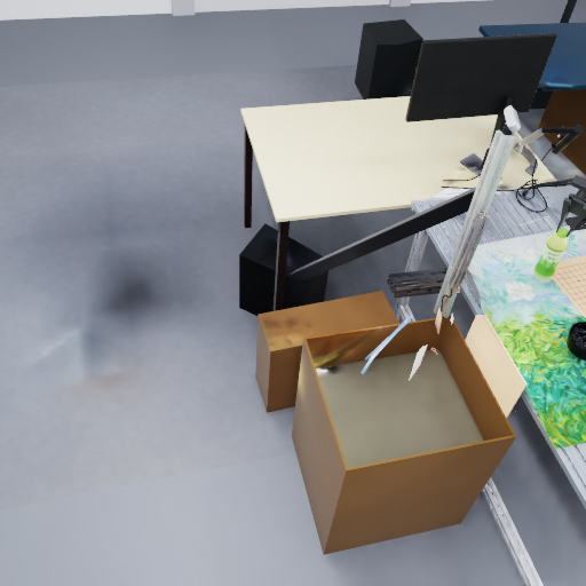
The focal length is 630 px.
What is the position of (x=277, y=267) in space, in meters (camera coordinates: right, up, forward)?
(-0.064, 0.107, 2.599)

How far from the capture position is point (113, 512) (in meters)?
2.273

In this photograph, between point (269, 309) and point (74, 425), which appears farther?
point (269, 309)

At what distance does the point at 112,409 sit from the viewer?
256.1cm

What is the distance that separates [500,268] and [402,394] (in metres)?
0.559

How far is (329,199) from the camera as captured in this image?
2.472 metres

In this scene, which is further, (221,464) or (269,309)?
(269,309)

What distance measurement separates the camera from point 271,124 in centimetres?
281.3

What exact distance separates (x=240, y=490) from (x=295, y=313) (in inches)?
27.62

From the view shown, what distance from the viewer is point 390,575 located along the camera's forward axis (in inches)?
86.02

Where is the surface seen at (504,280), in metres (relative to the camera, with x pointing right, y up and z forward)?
(0.721, 0.041, 2.135)

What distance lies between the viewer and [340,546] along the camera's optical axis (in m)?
2.195

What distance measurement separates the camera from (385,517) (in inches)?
82.38

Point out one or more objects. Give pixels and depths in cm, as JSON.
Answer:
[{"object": "desk monitor", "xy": [477, 62], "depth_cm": 230.8}, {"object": "green tea bottle", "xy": [559, 247], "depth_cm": 199.4}]

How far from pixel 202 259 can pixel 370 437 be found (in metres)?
1.513

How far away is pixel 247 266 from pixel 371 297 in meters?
0.580

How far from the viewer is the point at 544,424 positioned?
1747mm

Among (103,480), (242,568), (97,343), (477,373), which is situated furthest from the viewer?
(97,343)
